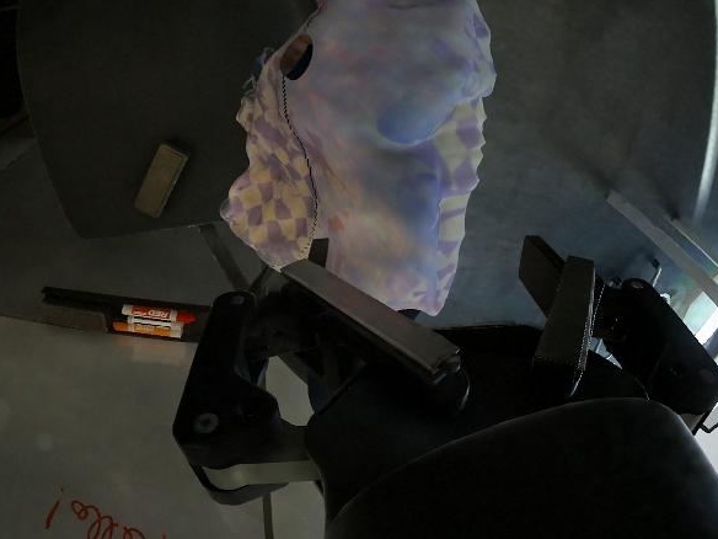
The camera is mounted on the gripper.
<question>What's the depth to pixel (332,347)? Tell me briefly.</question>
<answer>The range from the camera to pixel (332,347) is 99 mm.</answer>
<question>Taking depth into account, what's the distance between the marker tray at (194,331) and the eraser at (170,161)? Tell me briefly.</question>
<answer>The distance of the marker tray at (194,331) from the eraser at (170,161) is about 287 mm.</answer>
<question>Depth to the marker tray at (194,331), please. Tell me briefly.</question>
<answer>The marker tray at (194,331) is at a depth of 610 mm.</answer>
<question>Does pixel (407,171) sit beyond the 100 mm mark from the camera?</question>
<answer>Yes</answer>
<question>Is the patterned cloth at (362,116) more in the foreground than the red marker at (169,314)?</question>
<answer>Yes</answer>
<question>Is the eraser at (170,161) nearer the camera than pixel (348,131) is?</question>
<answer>No</answer>
